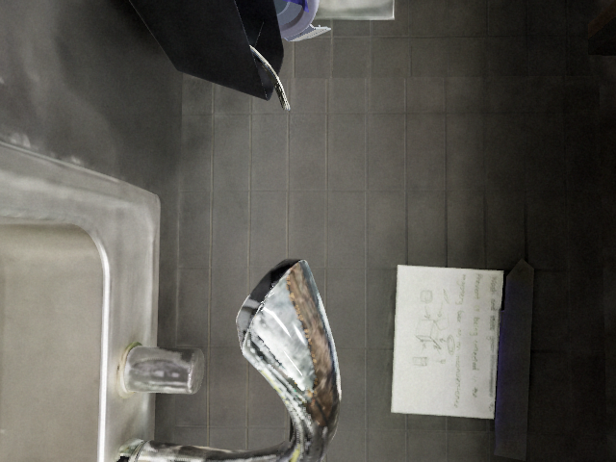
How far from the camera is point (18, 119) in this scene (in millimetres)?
266

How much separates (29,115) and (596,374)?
24.26 inches

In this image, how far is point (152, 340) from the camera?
1.450ft

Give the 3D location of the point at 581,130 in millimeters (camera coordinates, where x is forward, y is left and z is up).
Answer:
(492, -336, 123)

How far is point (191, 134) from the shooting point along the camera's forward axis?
1.735ft

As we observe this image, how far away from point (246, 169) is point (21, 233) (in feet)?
0.817

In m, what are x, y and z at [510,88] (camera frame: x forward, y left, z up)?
(0.500, -0.251, 0.177)

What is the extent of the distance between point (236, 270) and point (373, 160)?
8.68 inches

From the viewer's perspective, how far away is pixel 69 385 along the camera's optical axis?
1.186 feet

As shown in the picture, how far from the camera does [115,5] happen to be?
1.228ft

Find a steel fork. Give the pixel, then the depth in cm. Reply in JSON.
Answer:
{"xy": [281, 91], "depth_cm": 34.9}

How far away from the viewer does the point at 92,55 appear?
342 millimetres

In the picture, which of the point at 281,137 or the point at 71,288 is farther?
the point at 281,137

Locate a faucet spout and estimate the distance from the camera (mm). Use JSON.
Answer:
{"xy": [284, 344], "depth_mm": 206}

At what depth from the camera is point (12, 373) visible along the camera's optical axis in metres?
0.364

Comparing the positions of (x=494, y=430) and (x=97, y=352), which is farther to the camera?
(x=494, y=430)

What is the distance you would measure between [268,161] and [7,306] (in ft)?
0.991

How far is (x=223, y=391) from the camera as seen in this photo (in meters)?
0.513

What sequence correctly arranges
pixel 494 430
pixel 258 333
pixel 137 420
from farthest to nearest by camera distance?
pixel 494 430, pixel 137 420, pixel 258 333
